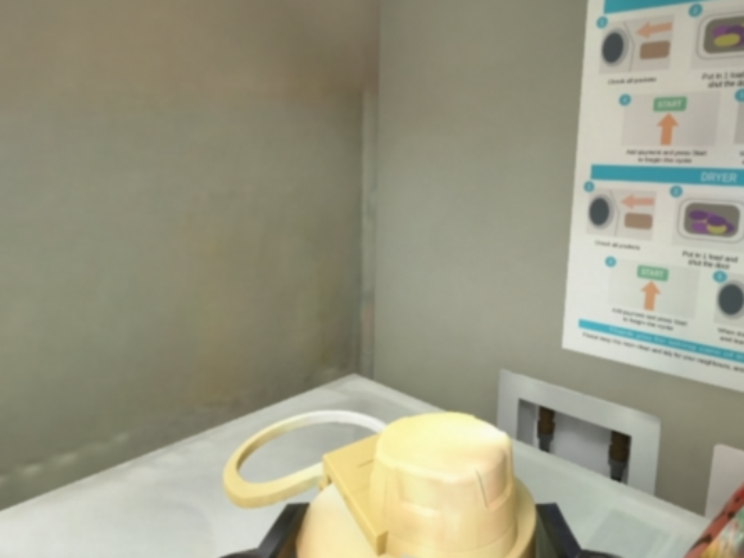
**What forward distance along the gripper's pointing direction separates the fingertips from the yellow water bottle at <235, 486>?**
Approximately 0.020 meters

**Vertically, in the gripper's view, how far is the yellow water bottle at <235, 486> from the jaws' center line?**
Up 0.005 meters

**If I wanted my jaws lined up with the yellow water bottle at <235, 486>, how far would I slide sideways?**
Left 0.067 meters

